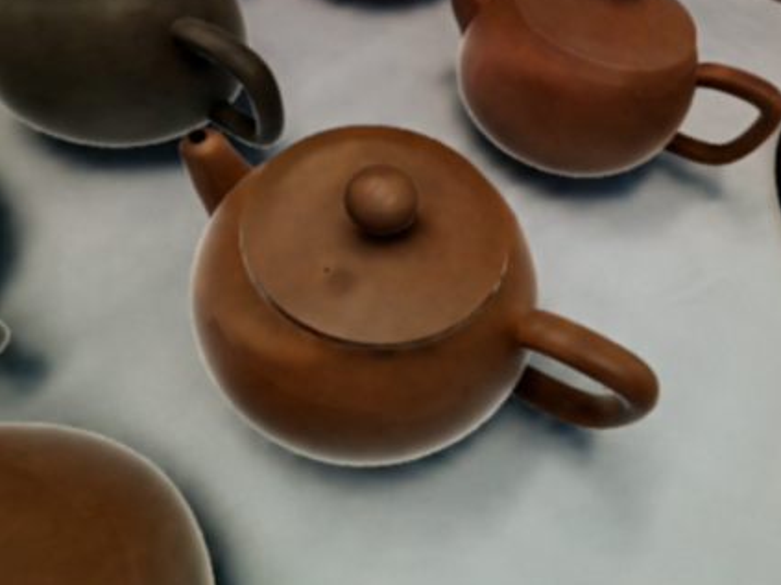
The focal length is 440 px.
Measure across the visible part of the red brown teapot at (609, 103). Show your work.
Real span ≈ 10.3 cm
Endpoints: (461, 43), (743, 158)
Span in pixels = √((743 - 461)² + (158 - 43)²) = 305 px
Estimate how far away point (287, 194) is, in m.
0.08
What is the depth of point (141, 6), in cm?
10.9
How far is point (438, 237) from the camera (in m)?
0.08
